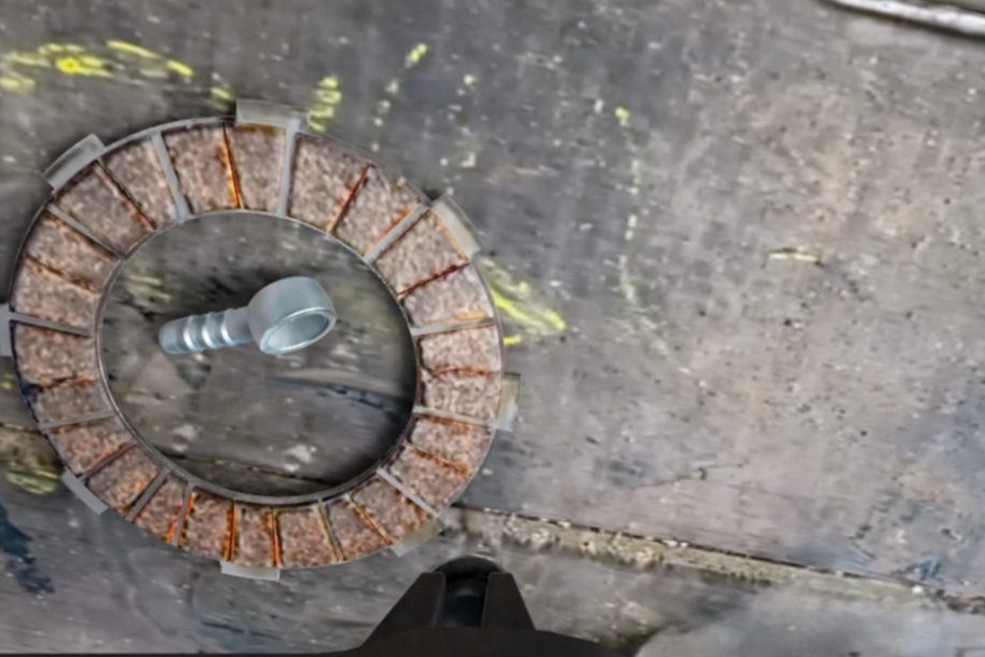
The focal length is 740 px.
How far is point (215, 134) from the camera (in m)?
0.15
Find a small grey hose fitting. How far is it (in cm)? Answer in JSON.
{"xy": [278, 310], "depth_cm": 14.4}
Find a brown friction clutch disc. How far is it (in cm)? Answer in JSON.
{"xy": [281, 164], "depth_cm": 14.8}
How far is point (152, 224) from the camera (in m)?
0.15
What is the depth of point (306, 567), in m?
0.18
